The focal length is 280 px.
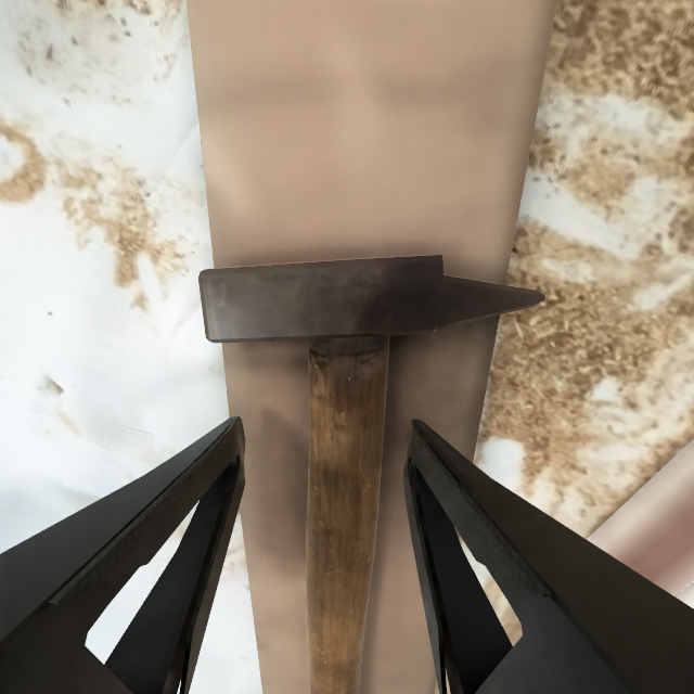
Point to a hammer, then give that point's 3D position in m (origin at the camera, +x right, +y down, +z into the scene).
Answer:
[349,440], at (0.001, 0.033, 0.098)

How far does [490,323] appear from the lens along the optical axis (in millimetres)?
105

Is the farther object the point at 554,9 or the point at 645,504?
the point at 645,504

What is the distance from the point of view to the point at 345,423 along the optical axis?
9.6 cm

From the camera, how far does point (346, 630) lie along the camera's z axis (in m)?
0.126

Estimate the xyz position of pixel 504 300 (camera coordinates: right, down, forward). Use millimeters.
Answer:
(47, -14, 84)

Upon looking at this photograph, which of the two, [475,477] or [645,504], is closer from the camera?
[475,477]

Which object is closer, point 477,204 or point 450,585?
point 450,585

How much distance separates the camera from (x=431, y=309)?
84 millimetres

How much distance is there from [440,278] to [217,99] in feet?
0.272

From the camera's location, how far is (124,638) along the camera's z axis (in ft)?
0.200

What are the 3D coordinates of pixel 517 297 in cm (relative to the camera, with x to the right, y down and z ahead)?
(5.0, -1.5, 8.3)

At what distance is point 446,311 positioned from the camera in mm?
84

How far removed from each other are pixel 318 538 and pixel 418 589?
0.081 metres

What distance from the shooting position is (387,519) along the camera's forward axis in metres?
0.134

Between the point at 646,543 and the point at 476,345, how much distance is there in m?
0.150

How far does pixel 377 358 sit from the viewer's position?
0.091 meters
